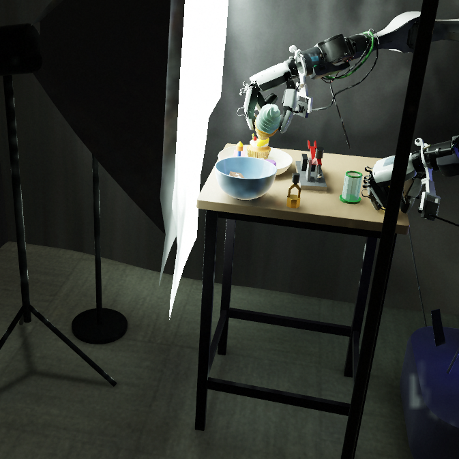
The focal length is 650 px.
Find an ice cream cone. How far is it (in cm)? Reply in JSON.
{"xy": [265, 125], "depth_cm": 147.4}
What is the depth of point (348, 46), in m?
1.54
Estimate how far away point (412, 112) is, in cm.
101.7
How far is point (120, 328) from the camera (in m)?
2.31
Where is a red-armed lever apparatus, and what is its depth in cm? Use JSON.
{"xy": [315, 179], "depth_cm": 164.8}
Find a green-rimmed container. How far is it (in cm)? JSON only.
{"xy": [353, 176], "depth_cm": 153.2}
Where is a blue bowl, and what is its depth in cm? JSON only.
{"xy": [262, 181], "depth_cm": 150.2}
